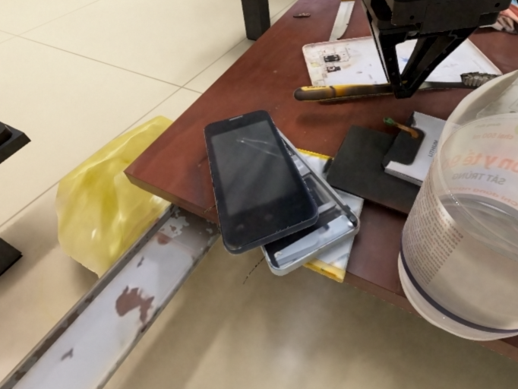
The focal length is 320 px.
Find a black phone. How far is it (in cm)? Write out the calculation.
Position in the image: (246, 172)
Edge pixels: (214, 193), (293, 161)
Span in pixels = sqrt((293 - 214)**2 + (193 - 161)**2) = 85 px
Real span ~ 6.1 cm
Distance = focal length * real span / span in pixels = 320 * 6.1 / 85 = 23.0 cm
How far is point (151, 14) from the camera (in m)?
0.901
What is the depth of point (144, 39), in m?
0.787
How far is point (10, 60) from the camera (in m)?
0.761
